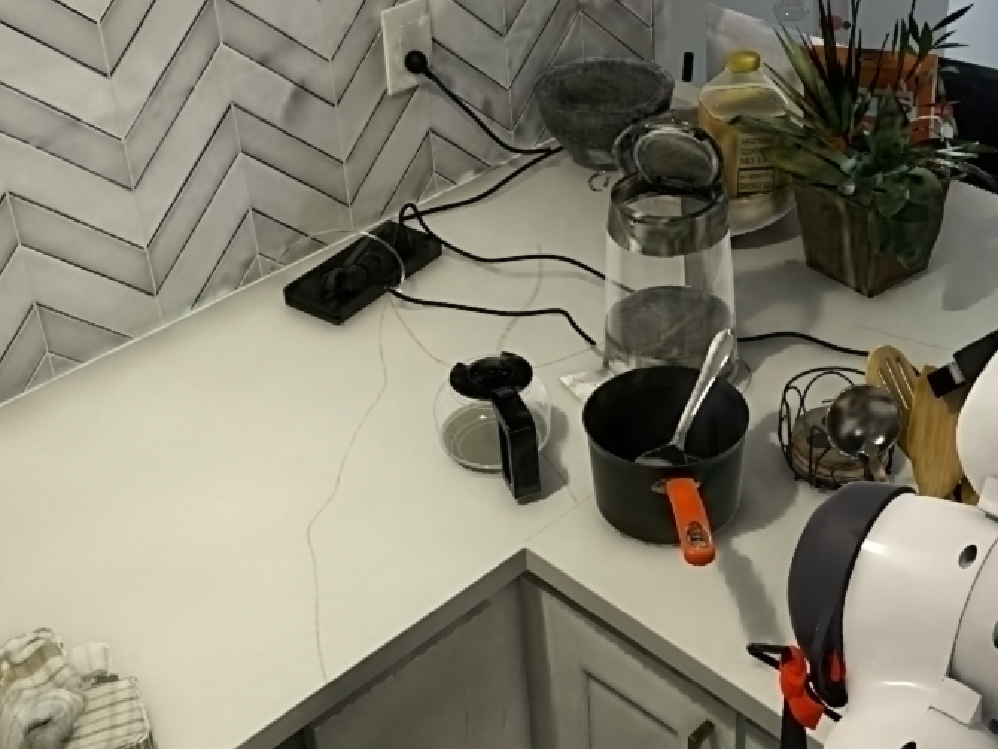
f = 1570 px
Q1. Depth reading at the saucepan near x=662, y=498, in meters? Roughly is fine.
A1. 1.5

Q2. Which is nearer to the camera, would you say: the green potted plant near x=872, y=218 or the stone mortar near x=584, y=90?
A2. green potted plant

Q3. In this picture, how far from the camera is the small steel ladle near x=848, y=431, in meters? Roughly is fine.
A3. 1.4

